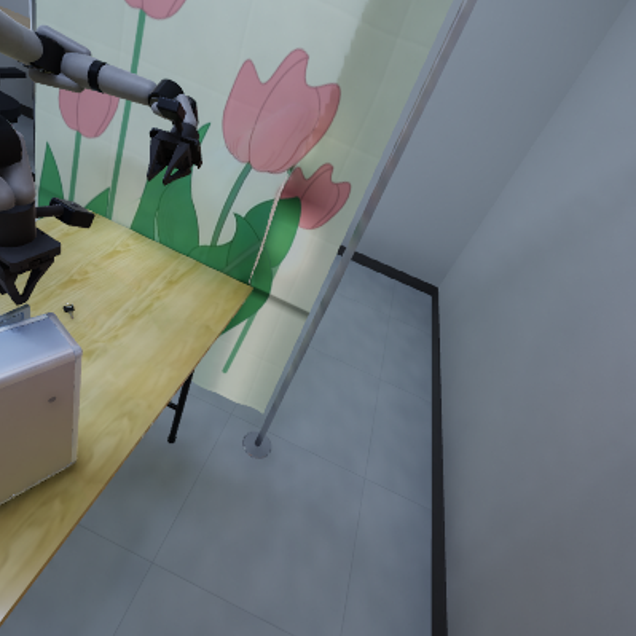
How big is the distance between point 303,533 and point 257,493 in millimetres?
205

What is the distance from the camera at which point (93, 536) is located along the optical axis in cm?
125.8

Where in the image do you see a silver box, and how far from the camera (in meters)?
[24, 386], 0.479 meters

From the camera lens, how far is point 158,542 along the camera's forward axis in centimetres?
131.7

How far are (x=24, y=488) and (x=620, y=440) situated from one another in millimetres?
1225

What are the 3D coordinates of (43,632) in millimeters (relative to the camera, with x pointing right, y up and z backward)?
(-703, -789, -1071)

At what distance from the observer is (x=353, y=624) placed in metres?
1.38

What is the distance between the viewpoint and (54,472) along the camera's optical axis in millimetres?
643

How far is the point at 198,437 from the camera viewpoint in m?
1.62

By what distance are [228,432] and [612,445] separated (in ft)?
4.01

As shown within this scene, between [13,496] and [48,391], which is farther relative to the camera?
[13,496]

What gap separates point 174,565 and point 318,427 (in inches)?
30.35

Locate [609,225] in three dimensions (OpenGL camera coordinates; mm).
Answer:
(944, 314, -1461)

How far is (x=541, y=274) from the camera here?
5.774 ft

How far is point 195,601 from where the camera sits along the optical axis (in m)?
1.25

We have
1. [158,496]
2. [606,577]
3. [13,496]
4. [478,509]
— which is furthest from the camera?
[478,509]

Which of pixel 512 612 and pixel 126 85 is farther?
pixel 512 612

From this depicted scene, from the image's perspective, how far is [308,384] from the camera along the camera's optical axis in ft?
6.70
